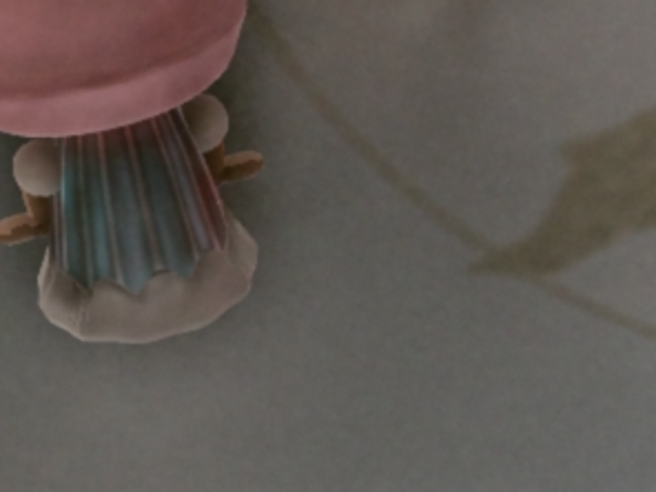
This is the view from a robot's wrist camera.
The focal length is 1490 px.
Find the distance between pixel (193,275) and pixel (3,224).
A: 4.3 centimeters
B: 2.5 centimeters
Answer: B: 2.5 centimeters
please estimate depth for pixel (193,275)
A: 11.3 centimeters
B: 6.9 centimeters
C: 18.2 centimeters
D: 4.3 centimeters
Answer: C: 18.2 centimeters
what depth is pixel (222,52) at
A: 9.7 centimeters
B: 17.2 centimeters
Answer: B: 17.2 centimeters
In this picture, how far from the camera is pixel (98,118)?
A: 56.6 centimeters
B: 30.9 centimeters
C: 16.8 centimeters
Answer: C: 16.8 centimeters
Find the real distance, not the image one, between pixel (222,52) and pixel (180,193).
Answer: 1.9 centimeters.
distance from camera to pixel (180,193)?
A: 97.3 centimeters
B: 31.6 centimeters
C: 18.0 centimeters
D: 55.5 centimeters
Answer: C: 18.0 centimeters
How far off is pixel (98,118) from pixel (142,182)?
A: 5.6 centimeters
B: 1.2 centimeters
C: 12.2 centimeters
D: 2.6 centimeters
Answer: B: 1.2 centimeters
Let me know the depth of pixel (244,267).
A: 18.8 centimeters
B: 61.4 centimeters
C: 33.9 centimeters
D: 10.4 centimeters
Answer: A: 18.8 centimeters
